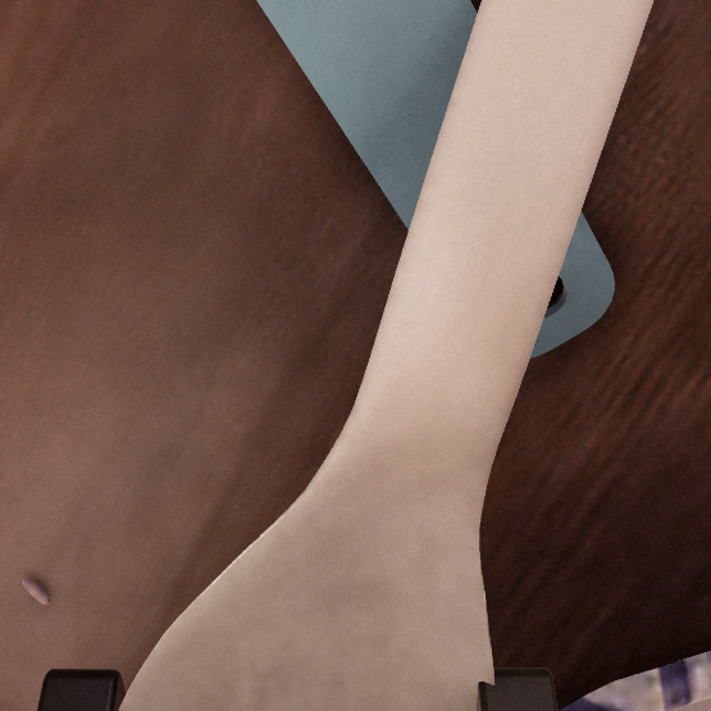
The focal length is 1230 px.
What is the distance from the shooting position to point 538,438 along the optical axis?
0.198 m

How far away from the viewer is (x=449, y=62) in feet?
0.529

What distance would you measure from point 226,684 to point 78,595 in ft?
0.308

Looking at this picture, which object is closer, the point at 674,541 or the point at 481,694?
the point at 481,694

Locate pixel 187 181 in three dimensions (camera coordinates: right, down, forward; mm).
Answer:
(-25, -26, 185)

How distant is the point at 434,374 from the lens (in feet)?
0.318

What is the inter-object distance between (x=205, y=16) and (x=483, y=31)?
3.87 inches

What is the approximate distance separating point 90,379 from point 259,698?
0.085 metres

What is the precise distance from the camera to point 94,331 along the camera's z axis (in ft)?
0.630

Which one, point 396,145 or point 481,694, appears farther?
point 396,145

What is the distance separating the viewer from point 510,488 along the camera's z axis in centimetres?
20.1

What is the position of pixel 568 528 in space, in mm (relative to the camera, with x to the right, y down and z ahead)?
(35, 29, 203)

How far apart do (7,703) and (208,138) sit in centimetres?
10.5

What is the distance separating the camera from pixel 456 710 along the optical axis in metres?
0.119

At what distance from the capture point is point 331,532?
0.360 feet

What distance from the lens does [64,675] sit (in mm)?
115

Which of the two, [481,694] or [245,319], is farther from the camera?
[245,319]

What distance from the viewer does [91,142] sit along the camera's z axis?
18.3 centimetres

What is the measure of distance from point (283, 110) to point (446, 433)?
0.309ft

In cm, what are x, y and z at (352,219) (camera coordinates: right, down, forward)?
(0.0, -2.0, 18.7)

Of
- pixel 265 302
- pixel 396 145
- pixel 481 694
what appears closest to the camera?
pixel 481 694

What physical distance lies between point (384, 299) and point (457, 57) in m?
0.043

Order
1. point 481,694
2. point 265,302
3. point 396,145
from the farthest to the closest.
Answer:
point 265,302 → point 396,145 → point 481,694
